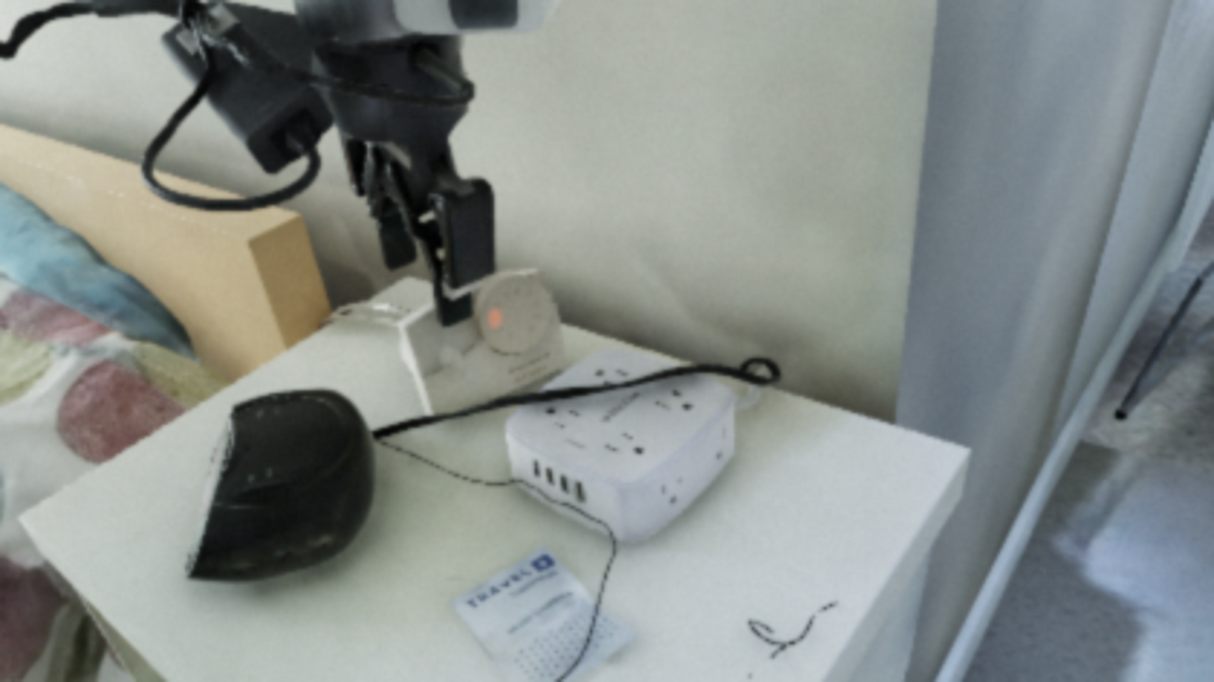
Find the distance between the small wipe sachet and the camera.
Maybe 16.3 inches.

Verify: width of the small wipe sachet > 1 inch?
yes

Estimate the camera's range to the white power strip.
Roughly 16.9 inches.

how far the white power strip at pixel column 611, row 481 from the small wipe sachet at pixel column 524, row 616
3.1 inches

